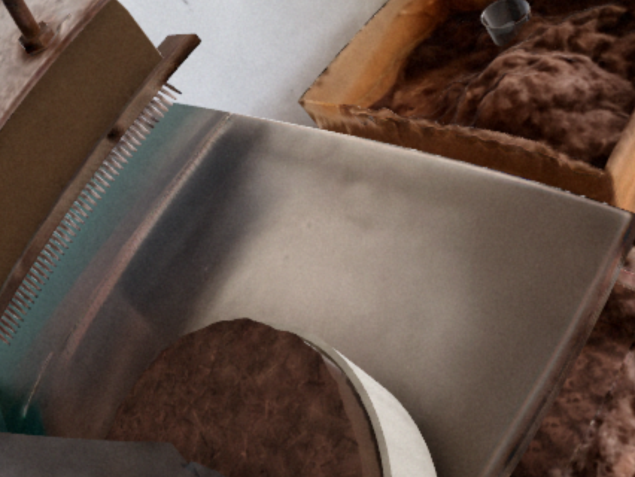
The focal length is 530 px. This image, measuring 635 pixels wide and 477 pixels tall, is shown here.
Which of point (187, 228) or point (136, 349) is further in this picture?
point (187, 228)

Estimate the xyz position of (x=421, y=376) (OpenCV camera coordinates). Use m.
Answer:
(0.028, 0.038, 0.141)

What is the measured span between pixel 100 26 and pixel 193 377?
0.148 m

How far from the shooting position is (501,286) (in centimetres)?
14.1

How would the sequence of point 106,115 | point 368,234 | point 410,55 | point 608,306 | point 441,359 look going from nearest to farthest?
point 441,359, point 368,234, point 106,115, point 608,306, point 410,55

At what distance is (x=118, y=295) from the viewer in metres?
0.251

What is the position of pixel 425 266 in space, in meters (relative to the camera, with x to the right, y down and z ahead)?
(0.033, 0.008, 0.159)

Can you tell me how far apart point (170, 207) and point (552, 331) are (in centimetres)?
19.7

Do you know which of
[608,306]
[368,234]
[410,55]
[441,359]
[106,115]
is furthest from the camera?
[410,55]

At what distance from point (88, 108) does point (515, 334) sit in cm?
18.6

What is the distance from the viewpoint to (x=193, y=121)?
0.990 ft

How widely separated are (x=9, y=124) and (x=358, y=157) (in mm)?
138

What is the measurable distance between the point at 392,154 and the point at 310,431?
0.387 ft

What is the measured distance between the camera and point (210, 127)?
28.4cm

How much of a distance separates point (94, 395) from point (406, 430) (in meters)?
0.164

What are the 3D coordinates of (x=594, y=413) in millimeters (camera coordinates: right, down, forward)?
(180, 112, 300)

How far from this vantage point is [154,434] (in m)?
0.128

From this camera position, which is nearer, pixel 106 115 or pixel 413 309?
pixel 413 309

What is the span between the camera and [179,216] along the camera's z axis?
0.254 meters

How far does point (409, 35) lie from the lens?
2.002 ft

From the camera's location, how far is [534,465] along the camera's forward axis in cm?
30.4

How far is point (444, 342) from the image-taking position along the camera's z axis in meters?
0.142

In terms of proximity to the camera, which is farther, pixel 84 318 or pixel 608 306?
pixel 608 306
